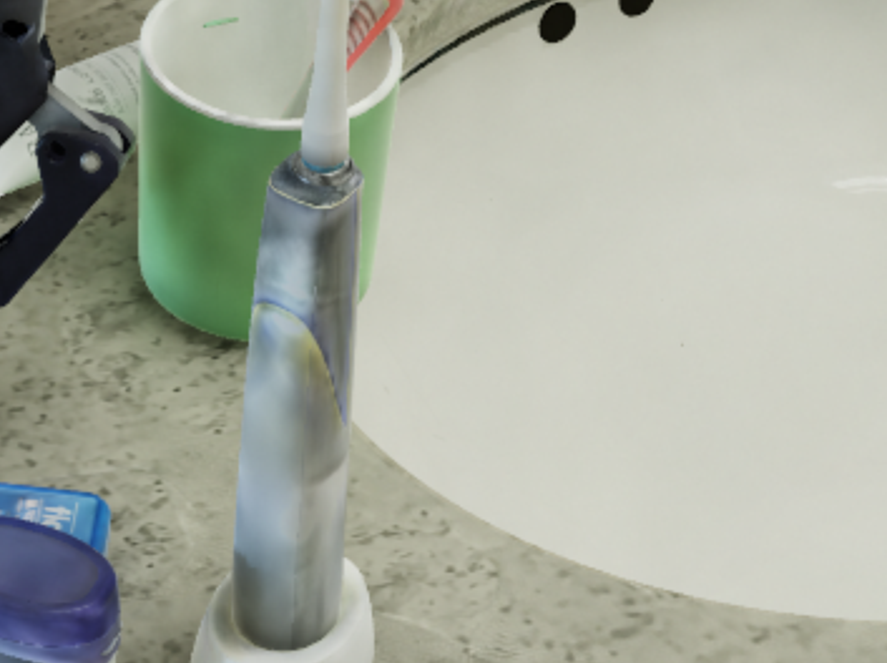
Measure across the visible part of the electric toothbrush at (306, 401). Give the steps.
Physical size ≈ 2.8 cm
Edge pixels: (243, 398), (351, 404)
Apparent size = √((351 - 243)² + (404 - 398)²) = 108 px
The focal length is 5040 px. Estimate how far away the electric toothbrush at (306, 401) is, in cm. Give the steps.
Distance from the camera = focal length · physical size / apparent size = 5040 · 2.8 / 108 = 130.7 cm
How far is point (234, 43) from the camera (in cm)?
150.6
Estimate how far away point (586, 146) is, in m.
1.705
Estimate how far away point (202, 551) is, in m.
1.420
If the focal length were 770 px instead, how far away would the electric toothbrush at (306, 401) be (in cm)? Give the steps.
Distance from the camera = focal length · physical size / apparent size = 770 · 2.8 / 108 = 20.0 cm
